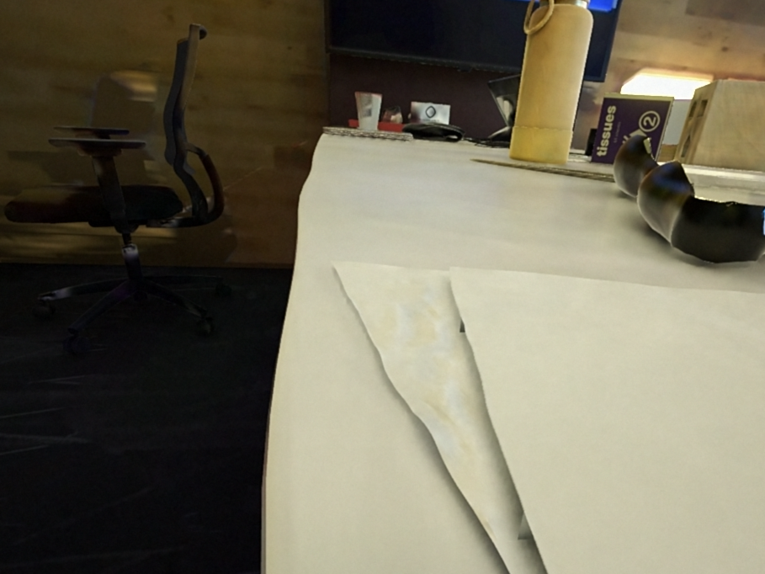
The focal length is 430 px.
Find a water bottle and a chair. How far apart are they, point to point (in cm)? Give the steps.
Water bottle: at (565, 49), depth ≈ 60.6 cm
Chair: at (47, 209), depth ≈ 131.4 cm
Difference across the image ≈ 136.4 cm
Depth difference = 131.4 − 60.6 = 70.8 cm
Total distance = √(difference across the image² + depth difference²) = √(136.4² + 70.8²) = 153.7 cm
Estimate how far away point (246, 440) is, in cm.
114.3
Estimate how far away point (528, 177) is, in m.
0.419
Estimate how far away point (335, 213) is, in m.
0.179
